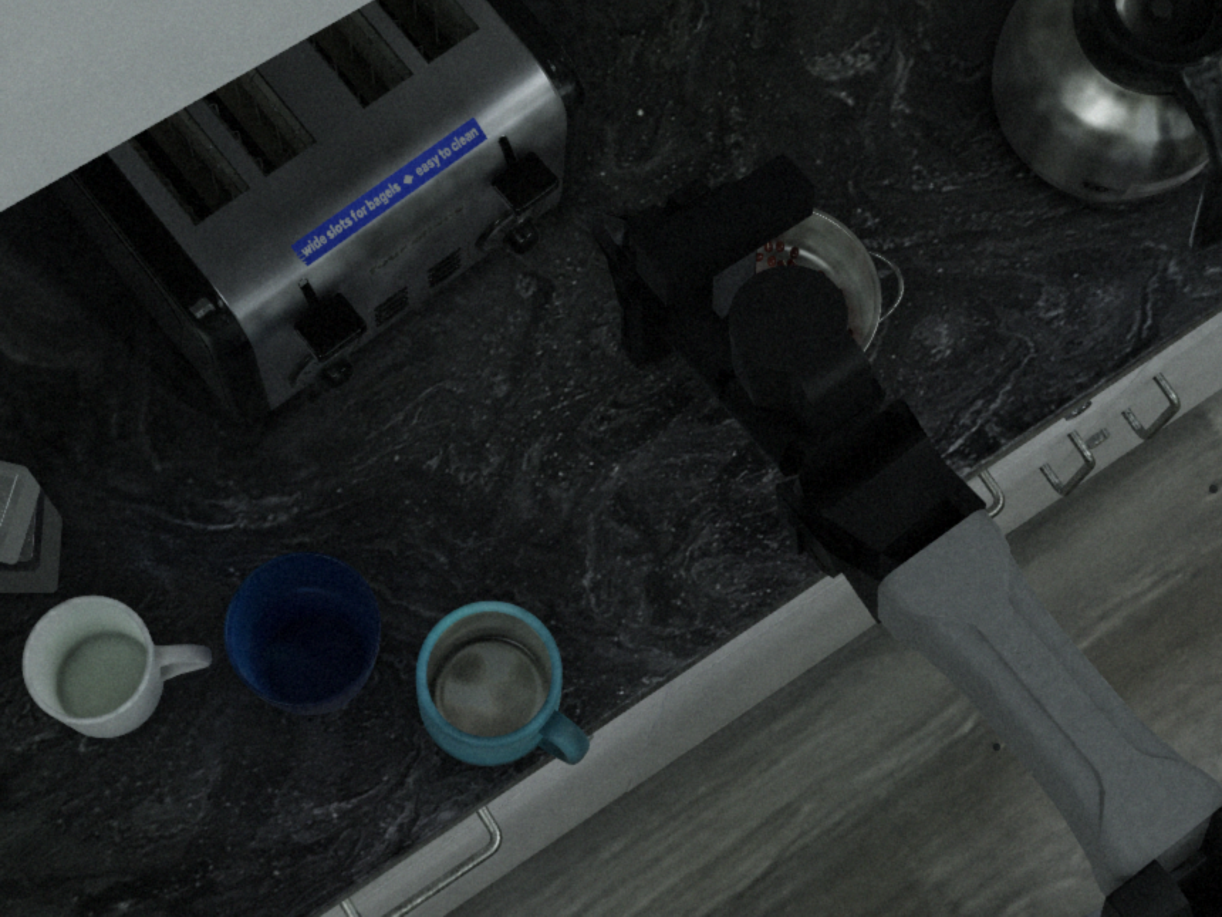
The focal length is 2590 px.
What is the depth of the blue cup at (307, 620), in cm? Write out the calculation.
Actual size: about 8.7 cm
Edge pixels: (267, 702), (339, 558)
Apparent size = sqrt((339 - 267)^2 + (702 - 558)^2) = 161 px
Depth = focal length * actual size / apparent size = 2590 * 8.7 / 161 = 140.0 cm
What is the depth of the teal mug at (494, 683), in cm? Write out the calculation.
Actual size: about 8.2 cm
Edge pixels: (416, 685), (562, 682)
Apparent size = sqrt((562 - 416)^2 + (685 - 682)^2) = 146 px
Depth = focal length * actual size / apparent size = 2590 * 8.2 / 146 = 145.5 cm
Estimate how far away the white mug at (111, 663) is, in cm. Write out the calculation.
Actual size: about 7.2 cm
Edge pixels: (77, 730), (137, 615)
Apparent size = sqrt((137 - 77)^2 + (730 - 615)^2) = 130 px
Depth = focal length * actual size / apparent size = 2590 * 7.2 / 130 = 143.4 cm
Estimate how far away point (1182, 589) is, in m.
2.484
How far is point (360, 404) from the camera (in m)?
1.591
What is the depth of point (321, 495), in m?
1.570
